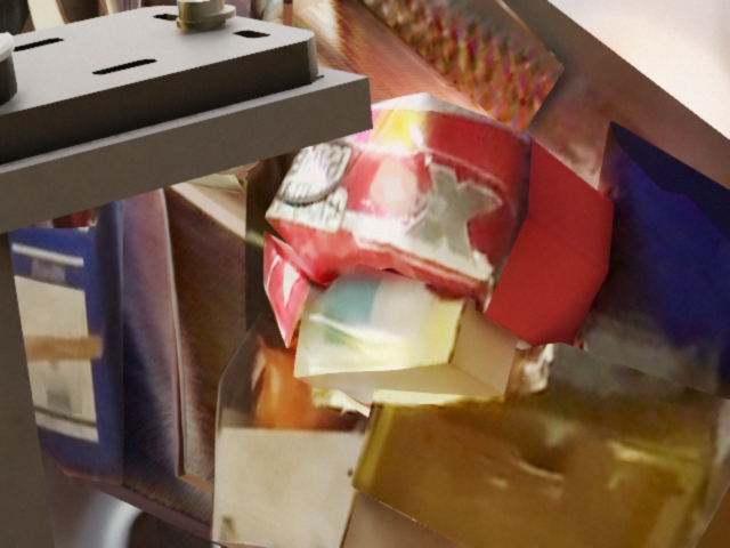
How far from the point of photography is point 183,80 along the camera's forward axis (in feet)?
1.341

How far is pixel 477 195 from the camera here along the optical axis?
2.833 feet

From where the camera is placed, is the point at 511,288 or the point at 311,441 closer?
the point at 511,288

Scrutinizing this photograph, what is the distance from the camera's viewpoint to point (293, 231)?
3.246 feet

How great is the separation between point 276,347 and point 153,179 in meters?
0.634

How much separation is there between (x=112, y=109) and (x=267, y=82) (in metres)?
0.039

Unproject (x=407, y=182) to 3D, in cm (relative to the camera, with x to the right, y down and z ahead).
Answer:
(2.0, -4.3, 90.5)

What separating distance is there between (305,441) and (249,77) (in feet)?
1.923

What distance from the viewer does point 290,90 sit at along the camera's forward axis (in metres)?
0.426

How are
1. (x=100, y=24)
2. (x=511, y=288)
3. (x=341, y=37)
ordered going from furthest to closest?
(x=341, y=37), (x=511, y=288), (x=100, y=24)

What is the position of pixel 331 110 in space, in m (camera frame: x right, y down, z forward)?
(-0.007, -0.036, 0.427)

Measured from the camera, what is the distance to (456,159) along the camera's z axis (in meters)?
0.878

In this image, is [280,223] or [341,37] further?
[280,223]

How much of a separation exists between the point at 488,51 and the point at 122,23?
48.8 cm

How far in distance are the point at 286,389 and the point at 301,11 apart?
20.7 cm

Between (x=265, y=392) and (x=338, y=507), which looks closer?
(x=338, y=507)

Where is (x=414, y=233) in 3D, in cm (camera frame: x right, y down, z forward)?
(2.3, -1.9, 89.6)

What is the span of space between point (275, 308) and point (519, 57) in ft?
0.599

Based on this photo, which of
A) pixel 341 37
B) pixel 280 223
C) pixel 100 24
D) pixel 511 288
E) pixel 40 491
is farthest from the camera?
pixel 280 223

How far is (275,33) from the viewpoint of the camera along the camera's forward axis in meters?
0.436

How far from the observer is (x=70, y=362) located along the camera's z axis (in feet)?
3.734

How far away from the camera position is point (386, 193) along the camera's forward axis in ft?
3.015

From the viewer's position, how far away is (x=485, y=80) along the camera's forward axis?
37.21 inches
